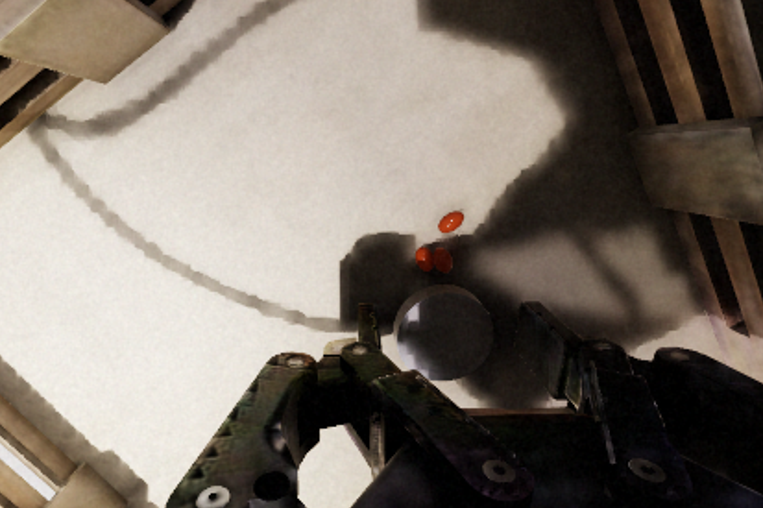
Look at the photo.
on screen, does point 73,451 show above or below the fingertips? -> Point 73,451 appears below the fingertips in the shot.
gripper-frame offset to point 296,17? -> Move 5.6 centimetres left, 10.8 centimetres up and 0.6 centimetres forward.
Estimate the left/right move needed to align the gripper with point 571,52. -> I'd say 3.8 centimetres right.
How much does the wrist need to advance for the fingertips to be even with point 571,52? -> Around 0.6 centimetres to go.
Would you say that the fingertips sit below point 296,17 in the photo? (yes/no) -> Yes.
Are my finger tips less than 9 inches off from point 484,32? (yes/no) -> Yes
